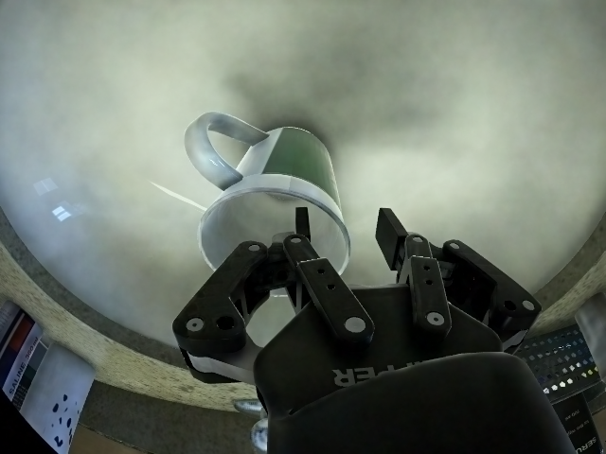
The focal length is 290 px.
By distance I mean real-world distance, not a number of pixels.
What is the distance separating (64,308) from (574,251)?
0.39 meters

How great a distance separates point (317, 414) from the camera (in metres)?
0.04

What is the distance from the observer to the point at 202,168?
145 mm

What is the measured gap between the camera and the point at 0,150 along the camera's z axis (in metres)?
0.12

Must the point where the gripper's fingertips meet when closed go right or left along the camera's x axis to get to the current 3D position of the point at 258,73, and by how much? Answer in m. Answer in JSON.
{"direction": "left", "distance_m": 0.059}

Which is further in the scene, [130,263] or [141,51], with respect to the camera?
[130,263]

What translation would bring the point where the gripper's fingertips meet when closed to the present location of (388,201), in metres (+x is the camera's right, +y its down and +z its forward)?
(0.059, -0.020, 0.093)

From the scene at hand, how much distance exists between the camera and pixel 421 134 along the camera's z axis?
0.714 ft

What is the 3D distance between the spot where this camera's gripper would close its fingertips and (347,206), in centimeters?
11.1

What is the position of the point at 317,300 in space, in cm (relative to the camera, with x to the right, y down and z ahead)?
(0.5, 2.3, 8.8)

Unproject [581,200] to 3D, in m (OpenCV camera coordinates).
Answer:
(0.188, -0.018, 0.127)

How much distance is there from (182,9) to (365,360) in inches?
9.06

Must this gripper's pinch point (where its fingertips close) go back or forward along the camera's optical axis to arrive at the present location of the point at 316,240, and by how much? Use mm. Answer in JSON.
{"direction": "forward", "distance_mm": 42}

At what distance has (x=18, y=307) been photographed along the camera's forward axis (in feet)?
0.63

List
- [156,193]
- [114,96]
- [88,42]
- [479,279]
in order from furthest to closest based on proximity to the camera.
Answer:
[156,193] → [114,96] → [88,42] → [479,279]

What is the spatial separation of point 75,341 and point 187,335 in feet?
0.87

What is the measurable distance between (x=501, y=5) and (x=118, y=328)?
14.66 inches

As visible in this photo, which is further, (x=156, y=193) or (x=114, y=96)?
(x=156, y=193)

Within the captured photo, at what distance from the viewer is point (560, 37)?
92mm

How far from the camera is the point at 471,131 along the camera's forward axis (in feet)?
0.64

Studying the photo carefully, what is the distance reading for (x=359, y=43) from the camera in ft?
0.57

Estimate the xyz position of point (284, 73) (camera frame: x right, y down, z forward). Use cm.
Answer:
(-1.4, -11.9, 20.0)

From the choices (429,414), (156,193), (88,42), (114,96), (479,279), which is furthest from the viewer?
(156,193)

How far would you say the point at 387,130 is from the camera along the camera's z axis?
0.736ft

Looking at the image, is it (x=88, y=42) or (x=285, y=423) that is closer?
(x=285, y=423)

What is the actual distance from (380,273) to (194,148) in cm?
19.4

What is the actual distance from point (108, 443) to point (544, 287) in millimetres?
495
